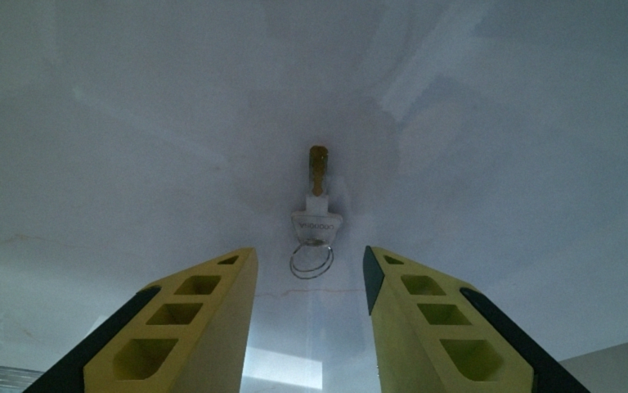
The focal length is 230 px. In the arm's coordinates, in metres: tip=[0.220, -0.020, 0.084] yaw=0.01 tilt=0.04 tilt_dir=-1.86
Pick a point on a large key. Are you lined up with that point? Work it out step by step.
Large key: at (323, 227)
Going straight down, the gripper lands at: (310, 235)
Gap right in the image: about 0.006 m
Gap up in the image: about 0.006 m
Image right, in the arm's axes = (cos(yaw), sin(yaw)) = (cos(0.01), sin(0.01)) = (1.000, 0.010)
Image up, in the arm's axes = (-sin(yaw), cos(yaw)) = (-0.010, 1.000)
Move = gap right * image right + gap up * image up = 0.006 * (1.000, 0.010) + 0.006 * (-0.010, 1.000) = (0.006, 0.006) m
New position = tip + move = (0.220, -0.020) + (0.006, 0.006) = (0.226, -0.014) m
Length of the move = sqrt(0.006^2 + 0.006^2) = 0.008 m
Lined up (within 0.02 m)? 0.008 < 0.02, so yes
